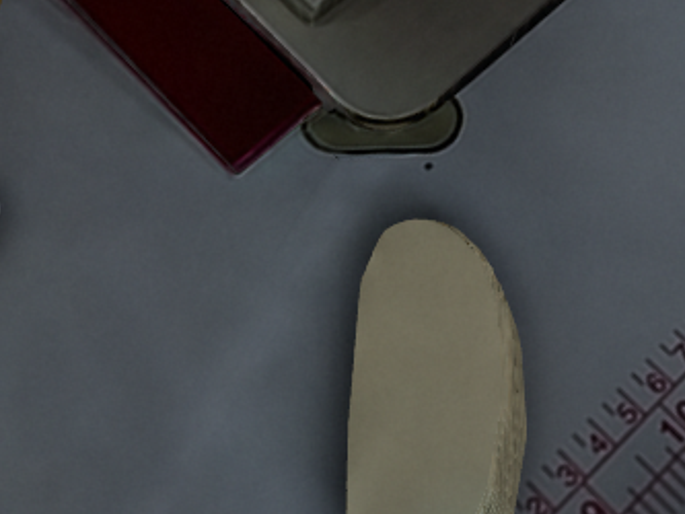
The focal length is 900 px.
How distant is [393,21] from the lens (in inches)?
9.58

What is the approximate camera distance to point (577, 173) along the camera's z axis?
0.751 ft

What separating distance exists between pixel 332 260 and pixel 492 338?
0.154ft

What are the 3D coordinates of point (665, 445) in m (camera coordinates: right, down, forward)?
(0.073, 0.042, 0.206)

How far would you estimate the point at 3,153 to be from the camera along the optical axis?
24.9 cm

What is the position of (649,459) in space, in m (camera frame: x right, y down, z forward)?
(0.069, 0.045, 0.205)

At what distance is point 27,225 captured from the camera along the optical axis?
241 millimetres

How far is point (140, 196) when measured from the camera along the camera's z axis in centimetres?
24.0

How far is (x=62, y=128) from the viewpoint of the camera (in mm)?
249

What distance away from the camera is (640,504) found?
0.202 meters

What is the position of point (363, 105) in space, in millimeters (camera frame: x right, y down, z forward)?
(6, -40, 237)

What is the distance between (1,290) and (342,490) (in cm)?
10.0

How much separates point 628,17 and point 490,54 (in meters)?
0.040

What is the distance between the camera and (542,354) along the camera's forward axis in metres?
0.215

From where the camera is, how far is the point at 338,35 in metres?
0.243
